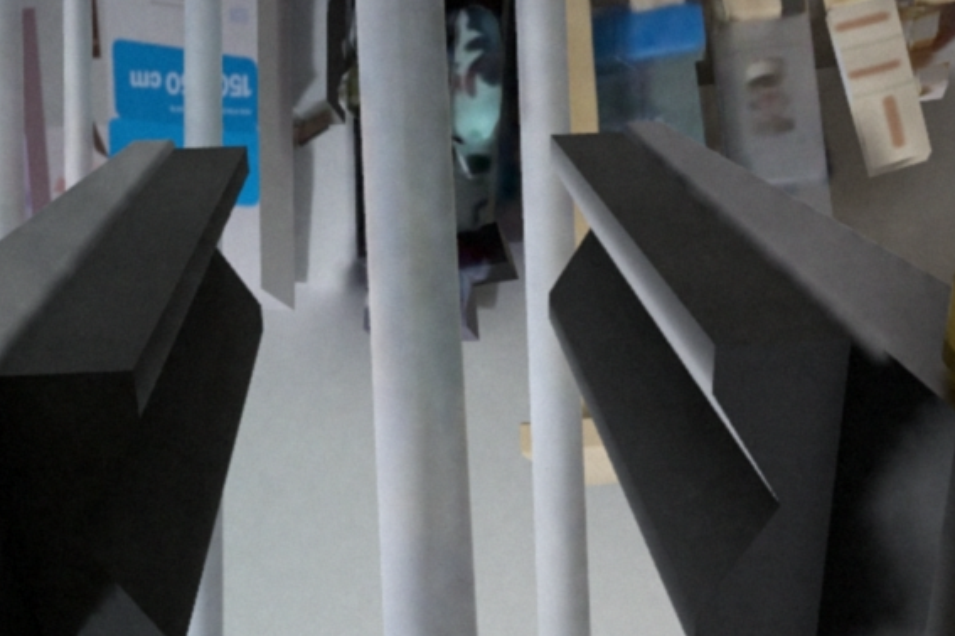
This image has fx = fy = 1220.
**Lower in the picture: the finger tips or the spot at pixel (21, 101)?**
the finger tips

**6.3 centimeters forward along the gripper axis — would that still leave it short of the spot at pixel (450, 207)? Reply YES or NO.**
NO

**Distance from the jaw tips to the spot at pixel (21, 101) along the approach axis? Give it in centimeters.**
roughly 18.3 centimeters

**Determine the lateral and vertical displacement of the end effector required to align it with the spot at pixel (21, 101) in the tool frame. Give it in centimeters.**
left 8.9 centimeters, down 1.2 centimeters

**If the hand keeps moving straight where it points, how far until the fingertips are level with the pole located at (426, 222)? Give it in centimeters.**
roughly 2.3 centimeters

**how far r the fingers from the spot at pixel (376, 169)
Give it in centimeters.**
roughly 2.9 centimeters

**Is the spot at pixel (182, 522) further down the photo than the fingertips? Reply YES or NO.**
YES

